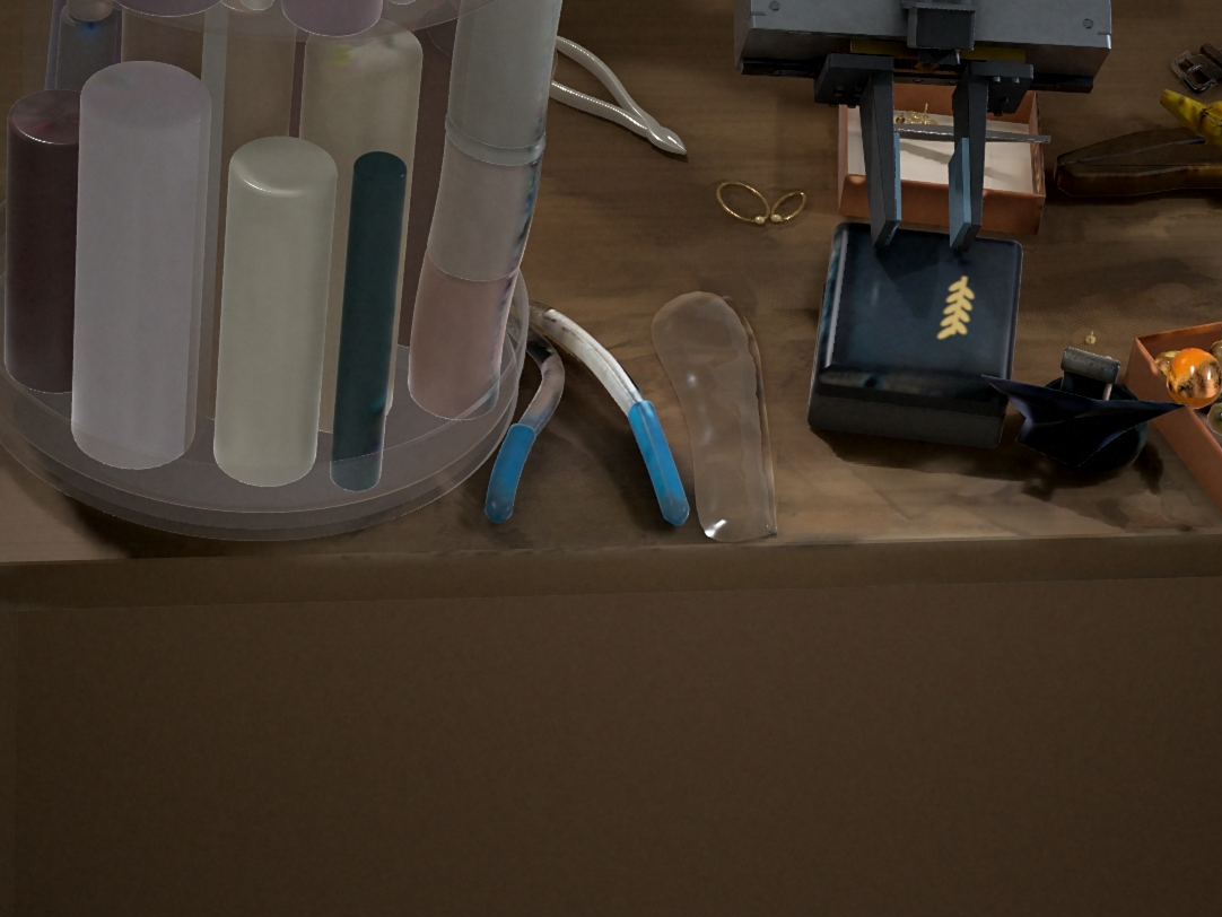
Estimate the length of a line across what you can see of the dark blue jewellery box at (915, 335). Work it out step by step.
Real span: about 9.1 cm
Endpoints: (904, 438), (928, 230)
Apparent span = sqrt((928 - 904)^2 + (438 - 230)^2) = 209 px
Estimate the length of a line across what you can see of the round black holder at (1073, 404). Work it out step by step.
Real span: about 4.8 cm
Endpoints: (1042, 454), (1105, 356)
Apparent span = sqrt((1105 - 1042)^2 + (454 - 356)^2) = 117 px
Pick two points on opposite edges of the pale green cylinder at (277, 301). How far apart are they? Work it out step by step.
Real span: about 4.0 cm
Endpoints: (221, 298), (327, 304)
Apparent span = sqrt((327 - 221)^2 + (304 - 298)^2) = 106 px
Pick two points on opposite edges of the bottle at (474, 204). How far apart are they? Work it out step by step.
Real span: about 3.8 cm
Endpoints: (437, 199), (532, 213)
Apparent span = sqrt((532 - 437)^2 + (213 - 199)^2) = 96 px
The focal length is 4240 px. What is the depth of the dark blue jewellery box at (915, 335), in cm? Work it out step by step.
Depth = focal length * real span / apparent span = 4240 * 9.1 / 209 = 184.6 cm
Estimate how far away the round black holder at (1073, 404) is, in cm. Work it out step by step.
Depth = focal length * real span / apparent span = 4240 * 4.8 / 117 = 173.9 cm
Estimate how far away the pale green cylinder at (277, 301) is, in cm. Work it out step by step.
Depth = focal length * real span / apparent span = 4240 * 4.0 / 106 = 160.0 cm
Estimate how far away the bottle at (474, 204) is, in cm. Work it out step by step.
Depth = focal length * real span / apparent span = 4240 * 3.8 / 96 = 167.8 cm
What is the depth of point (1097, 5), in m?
1.760
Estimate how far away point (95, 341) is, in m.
1.609
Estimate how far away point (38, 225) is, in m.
1.622
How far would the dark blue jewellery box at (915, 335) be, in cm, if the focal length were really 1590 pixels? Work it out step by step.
Depth = focal length * real span / apparent span = 1590 * 9.1 / 209 = 69.2 cm
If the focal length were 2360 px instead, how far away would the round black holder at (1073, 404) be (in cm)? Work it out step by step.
Depth = focal length * real span / apparent span = 2360 * 4.8 / 117 = 96.8 cm
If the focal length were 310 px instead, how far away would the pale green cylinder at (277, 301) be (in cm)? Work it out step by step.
Depth = focal length * real span / apparent span = 310 * 4.0 / 106 = 11.7 cm
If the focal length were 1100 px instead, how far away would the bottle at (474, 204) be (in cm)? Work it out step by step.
Depth = focal length * real span / apparent span = 1100 * 3.8 / 96 = 43.5 cm
